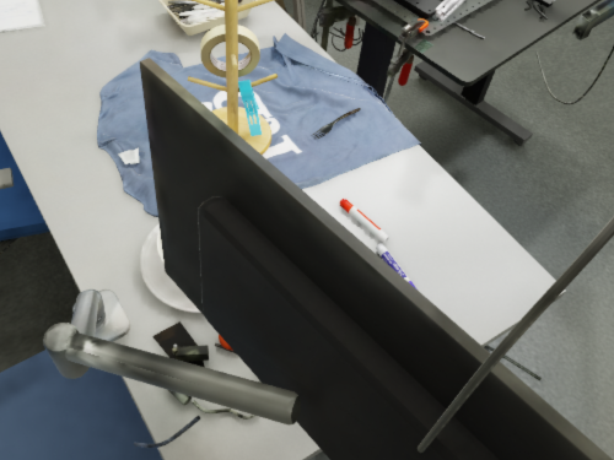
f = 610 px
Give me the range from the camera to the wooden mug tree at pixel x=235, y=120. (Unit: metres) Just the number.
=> 1.248
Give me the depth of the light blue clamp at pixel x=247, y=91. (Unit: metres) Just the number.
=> 1.186
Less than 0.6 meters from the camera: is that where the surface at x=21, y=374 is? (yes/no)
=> No
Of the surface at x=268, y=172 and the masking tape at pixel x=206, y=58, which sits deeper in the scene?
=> masking tape at pixel x=206, y=58
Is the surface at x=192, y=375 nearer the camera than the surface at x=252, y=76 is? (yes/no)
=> Yes
